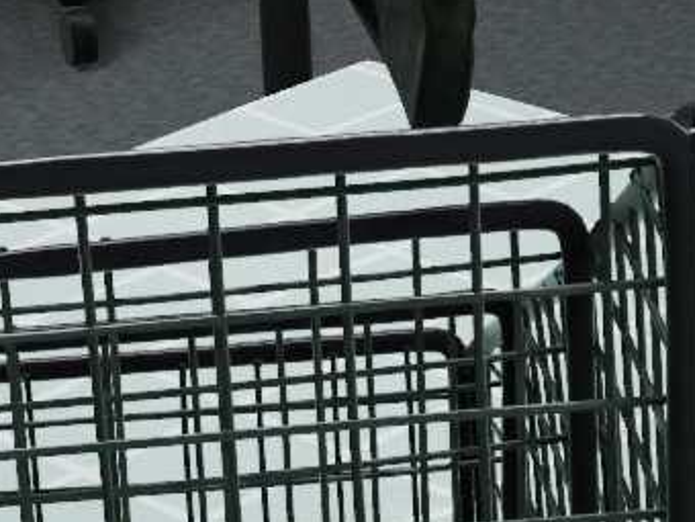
distance from camera to point (340, 351)? (Unit: mm)
Answer: 596 millimeters
What's the camera's distance to point (497, 218)? (Unit: mm)
Answer: 436 millimeters
Give the depth of point (225, 187) relative to the camera. (Unit: mm)
Answer: 989 millimeters
How far does the camera sit from point (111, 197)? (Unit: mm)
Answer: 985 millimeters
In this picture, how far from the camera is the black wire rack @ (681, 146)? (Unit: mm)
Answer: 343 millimeters
